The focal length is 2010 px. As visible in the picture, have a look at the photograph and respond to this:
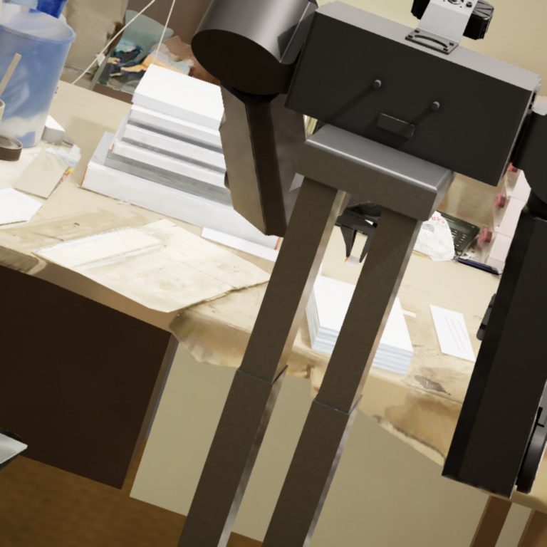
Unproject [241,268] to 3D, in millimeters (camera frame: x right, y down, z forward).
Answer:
(-48, -7, 3032)

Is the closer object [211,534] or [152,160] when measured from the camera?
[211,534]

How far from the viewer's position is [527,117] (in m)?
2.265

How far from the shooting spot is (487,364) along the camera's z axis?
91.15 inches

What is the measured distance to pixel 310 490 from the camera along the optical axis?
2305 millimetres

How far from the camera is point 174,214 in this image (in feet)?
10.366

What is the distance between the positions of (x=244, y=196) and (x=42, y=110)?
2.381 feet

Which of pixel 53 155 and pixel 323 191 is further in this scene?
pixel 53 155

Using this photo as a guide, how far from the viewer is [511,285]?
2290 mm

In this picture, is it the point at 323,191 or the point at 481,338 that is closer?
the point at 323,191

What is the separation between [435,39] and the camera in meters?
2.304

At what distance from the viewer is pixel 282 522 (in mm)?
2323

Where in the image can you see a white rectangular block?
[193,105]

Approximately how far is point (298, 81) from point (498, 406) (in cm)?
43.8

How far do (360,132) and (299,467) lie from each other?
0.388m

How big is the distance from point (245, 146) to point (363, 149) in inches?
11.56

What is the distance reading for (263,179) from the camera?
2.539m

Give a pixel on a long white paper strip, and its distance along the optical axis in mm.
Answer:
(454, 333), 3060 mm

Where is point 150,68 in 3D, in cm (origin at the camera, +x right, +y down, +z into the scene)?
(-20.2, -33.6, 330.7)

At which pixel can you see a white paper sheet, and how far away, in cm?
(12, 206), 297.3 cm
